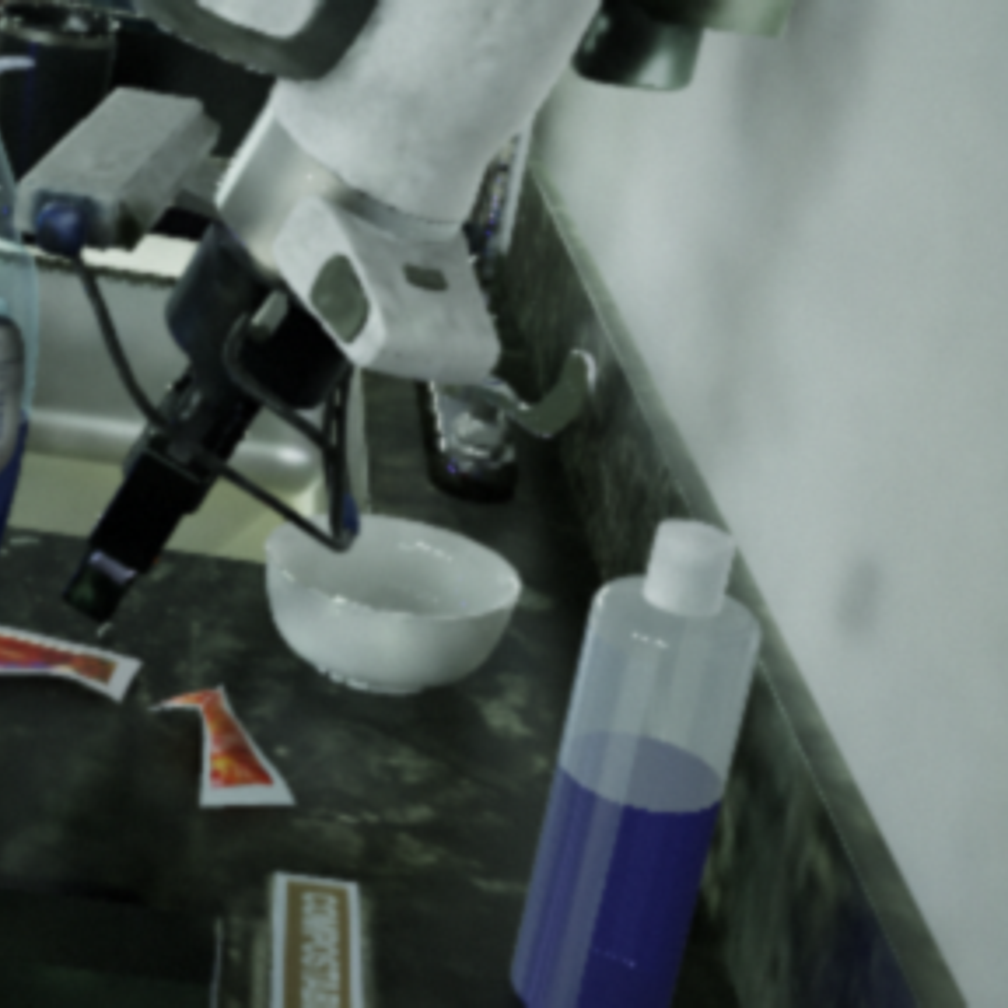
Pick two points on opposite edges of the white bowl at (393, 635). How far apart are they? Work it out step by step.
Real size ≈ 10.9 cm
Edge pixels: (269, 603), (513, 603)
Apparent size = 513 - 269 = 244 px
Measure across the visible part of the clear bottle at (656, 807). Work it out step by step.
Real size ≈ 5.7 cm
Edge pixels: (549, 784), (717, 821)
Apparent size = sqrt((717 - 549)^2 + (821 - 784)^2) = 172 px
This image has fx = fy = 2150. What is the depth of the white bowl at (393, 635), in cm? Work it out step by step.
Depth = focal length * real size / apparent size = 2150 * 10.9 / 244 = 96.0 cm
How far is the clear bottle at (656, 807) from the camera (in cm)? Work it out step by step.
Depth = focal length * real size / apparent size = 2150 * 5.7 / 172 = 71.2 cm
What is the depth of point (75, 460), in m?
1.60
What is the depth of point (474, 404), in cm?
123.7
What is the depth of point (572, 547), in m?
1.19
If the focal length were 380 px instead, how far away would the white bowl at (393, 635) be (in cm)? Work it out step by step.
Depth = focal length * real size / apparent size = 380 * 10.9 / 244 = 17.0 cm
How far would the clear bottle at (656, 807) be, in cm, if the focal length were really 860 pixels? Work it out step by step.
Depth = focal length * real size / apparent size = 860 * 5.7 / 172 = 28.5 cm
